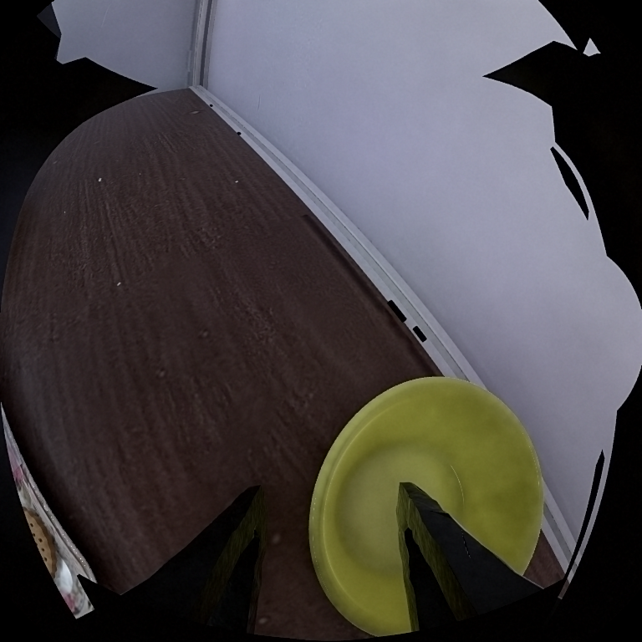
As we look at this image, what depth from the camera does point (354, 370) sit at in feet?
0.547

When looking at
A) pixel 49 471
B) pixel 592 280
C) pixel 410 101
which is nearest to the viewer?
pixel 49 471

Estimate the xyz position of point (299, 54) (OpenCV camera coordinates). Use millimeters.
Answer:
(-24, -297, 223)

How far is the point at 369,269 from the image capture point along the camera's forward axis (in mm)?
222

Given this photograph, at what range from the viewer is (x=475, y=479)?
0.420ft

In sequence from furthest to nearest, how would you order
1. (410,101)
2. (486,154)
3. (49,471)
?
1. (410,101)
2. (486,154)
3. (49,471)

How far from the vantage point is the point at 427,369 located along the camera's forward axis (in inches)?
7.04

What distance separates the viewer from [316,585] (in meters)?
0.097

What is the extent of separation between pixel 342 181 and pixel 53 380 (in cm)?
29.1

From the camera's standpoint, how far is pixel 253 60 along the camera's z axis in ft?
0.962

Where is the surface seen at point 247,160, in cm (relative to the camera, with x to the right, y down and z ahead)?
(-7.9, -17.4, 27.1)

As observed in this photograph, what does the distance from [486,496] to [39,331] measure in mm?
291

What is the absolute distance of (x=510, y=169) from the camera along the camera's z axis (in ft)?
0.428

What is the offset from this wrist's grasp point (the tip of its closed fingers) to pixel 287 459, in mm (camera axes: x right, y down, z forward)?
(-20, 9, 47)

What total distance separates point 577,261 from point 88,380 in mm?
287

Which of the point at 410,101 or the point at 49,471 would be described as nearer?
the point at 49,471

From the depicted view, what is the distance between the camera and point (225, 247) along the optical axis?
19.6cm

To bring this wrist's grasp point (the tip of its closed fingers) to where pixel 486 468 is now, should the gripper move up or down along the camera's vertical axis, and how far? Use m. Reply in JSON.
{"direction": "down", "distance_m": 0.020}

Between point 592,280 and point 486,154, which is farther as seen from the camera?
point 486,154

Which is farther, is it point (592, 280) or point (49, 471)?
point (592, 280)

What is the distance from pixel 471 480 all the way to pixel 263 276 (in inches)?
7.16

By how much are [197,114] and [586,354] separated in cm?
52.9

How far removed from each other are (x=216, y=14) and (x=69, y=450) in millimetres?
726

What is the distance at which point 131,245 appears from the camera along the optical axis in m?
0.178

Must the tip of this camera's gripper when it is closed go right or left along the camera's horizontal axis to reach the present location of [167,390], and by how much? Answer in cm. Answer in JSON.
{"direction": "left", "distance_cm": 8.5}

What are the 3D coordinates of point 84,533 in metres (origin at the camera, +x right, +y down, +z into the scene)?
(-0.118, 0.106, 0.080)

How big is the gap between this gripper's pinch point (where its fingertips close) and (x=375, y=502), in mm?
54
